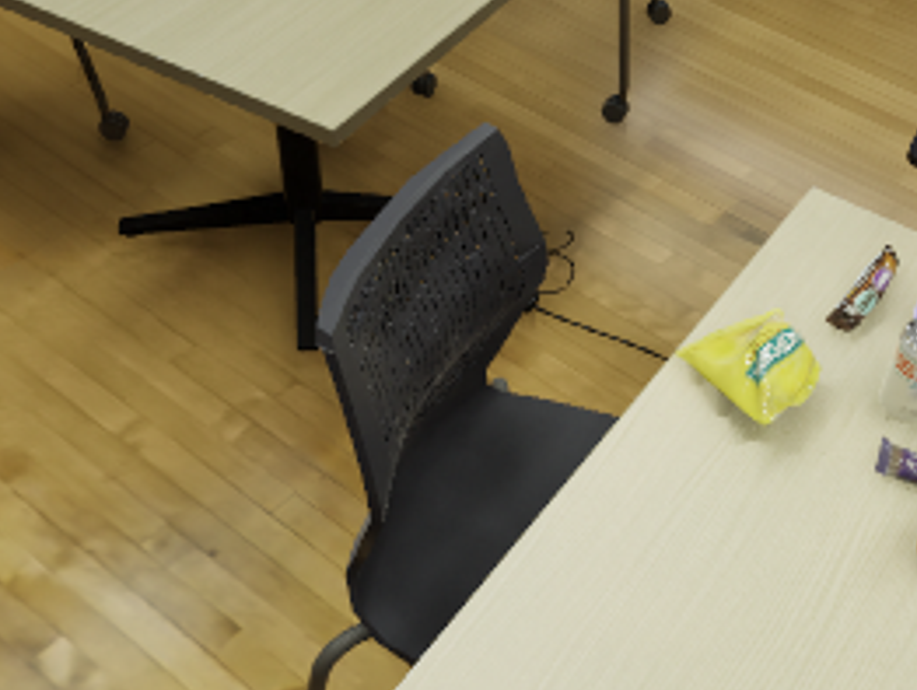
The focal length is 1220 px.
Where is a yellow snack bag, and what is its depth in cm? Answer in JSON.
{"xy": [778, 369], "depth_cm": 119.6}
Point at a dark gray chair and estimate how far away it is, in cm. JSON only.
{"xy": [425, 520], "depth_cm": 148.2}
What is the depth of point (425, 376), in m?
1.291
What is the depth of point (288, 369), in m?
2.196
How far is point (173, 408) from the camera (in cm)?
211.6
